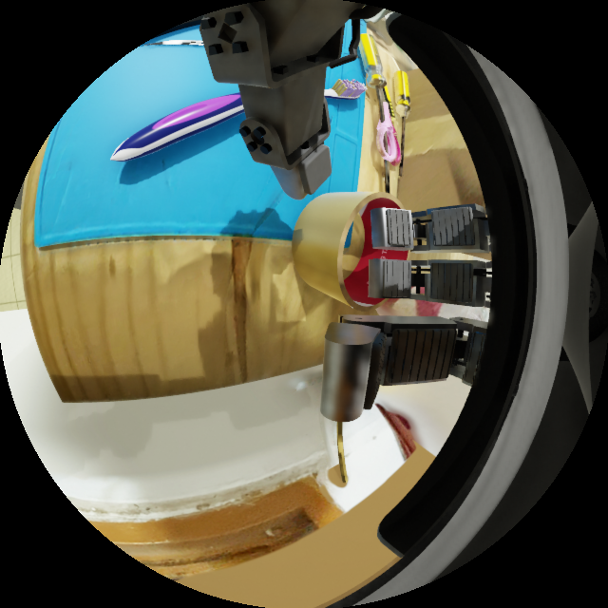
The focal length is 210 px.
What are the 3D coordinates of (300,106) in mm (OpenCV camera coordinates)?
(-1, -63, 46)

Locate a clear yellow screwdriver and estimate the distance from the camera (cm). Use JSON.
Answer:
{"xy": [380, 81], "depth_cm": 10.8}

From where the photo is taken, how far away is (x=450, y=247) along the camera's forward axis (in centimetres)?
9.2

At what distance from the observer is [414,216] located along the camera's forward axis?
0.11 meters

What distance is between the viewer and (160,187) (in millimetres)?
86

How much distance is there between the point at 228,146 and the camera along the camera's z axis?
9.7cm

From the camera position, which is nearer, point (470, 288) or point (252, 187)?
point (470, 288)

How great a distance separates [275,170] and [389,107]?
0.20 metres

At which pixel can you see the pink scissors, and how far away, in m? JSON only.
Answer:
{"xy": [395, 150], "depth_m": 0.155}

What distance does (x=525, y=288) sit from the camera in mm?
29

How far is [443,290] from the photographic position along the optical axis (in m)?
0.10

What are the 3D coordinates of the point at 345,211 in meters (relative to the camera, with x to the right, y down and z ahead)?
(0.023, -0.051, 0.108)

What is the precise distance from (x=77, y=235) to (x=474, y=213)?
0.22 meters

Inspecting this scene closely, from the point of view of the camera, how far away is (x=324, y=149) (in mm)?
71

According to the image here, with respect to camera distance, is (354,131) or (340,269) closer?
(340,269)

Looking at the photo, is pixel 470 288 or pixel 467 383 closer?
pixel 467 383

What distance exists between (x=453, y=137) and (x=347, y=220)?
0.17 meters

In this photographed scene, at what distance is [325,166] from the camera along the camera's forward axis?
0.08m

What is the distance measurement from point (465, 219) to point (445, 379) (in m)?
0.08
